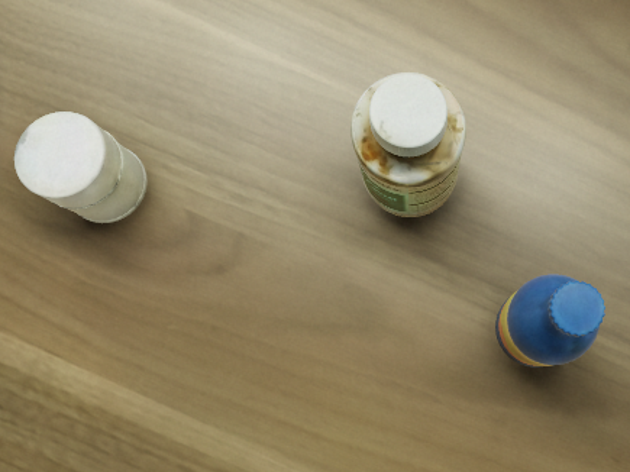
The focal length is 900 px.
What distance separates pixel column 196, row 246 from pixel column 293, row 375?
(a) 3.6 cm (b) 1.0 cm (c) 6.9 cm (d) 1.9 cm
c
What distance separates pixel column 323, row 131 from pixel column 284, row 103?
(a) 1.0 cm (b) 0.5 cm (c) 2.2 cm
c
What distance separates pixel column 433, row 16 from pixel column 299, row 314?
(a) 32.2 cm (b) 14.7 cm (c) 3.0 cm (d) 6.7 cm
b
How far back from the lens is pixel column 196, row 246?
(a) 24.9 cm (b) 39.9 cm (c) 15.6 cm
b
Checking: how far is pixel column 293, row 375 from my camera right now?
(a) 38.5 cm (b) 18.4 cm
a
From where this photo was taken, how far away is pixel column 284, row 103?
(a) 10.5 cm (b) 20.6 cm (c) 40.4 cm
c
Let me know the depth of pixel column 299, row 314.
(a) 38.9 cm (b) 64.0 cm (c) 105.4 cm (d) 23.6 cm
a
